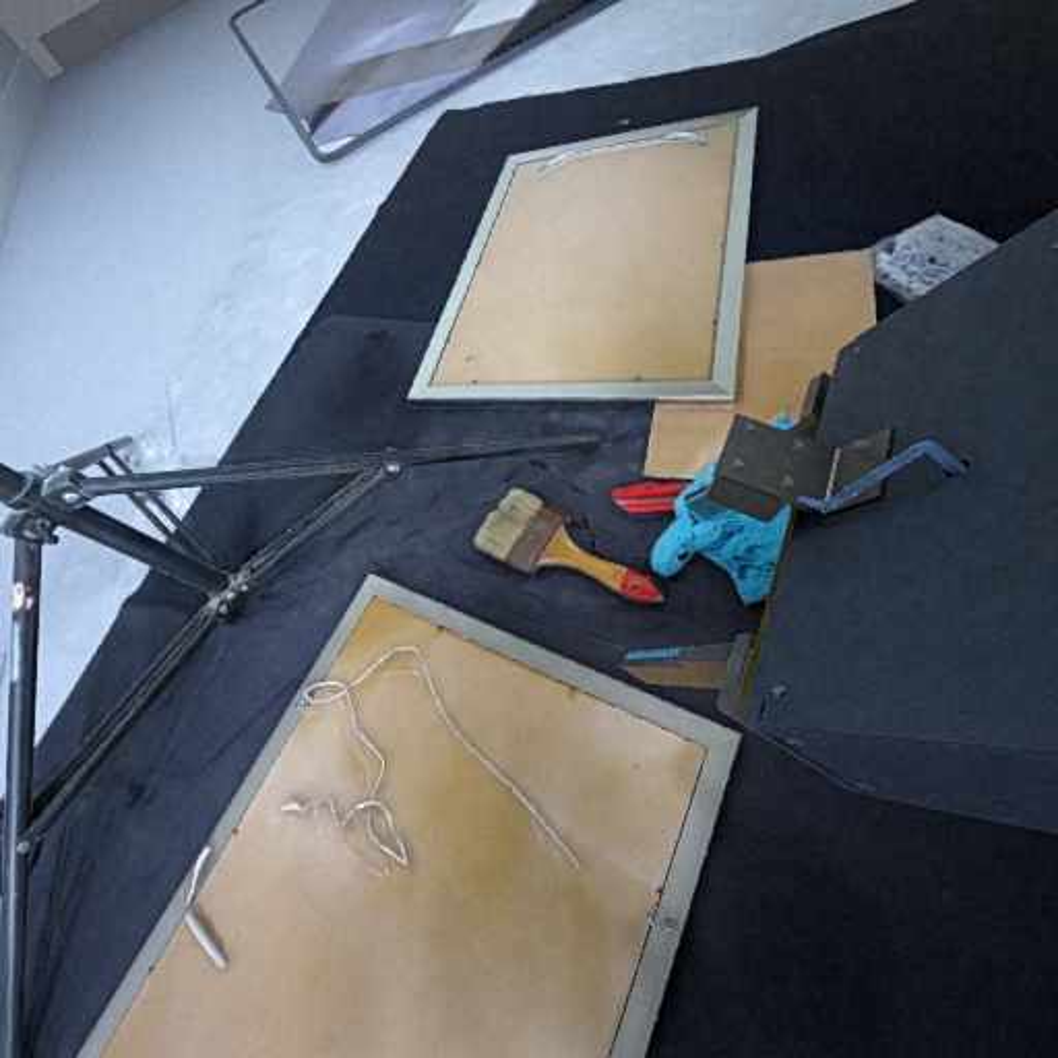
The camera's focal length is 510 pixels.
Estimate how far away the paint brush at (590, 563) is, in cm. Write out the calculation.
Physical size: about 20.3 cm
Edges: (487, 513), (663, 600)
Size in pixels = sqrt((663 - 487)^2 + (600 - 513)^2) = 196 px
Depth = focal length * physical size / size in pixels = 510 * 20.3 / 196 = 52.8 cm
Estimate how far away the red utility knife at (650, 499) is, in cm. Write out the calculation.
Physical size: about 6.4 cm
Edges: (611, 499), (675, 499)
Size in pixels = 675 - 611 = 64 px
Depth = focal length * physical size / size in pixels = 510 * 6.4 / 64 = 51.0 cm
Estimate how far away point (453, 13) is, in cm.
134.3
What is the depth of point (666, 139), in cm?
79.8
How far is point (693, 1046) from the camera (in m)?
0.33
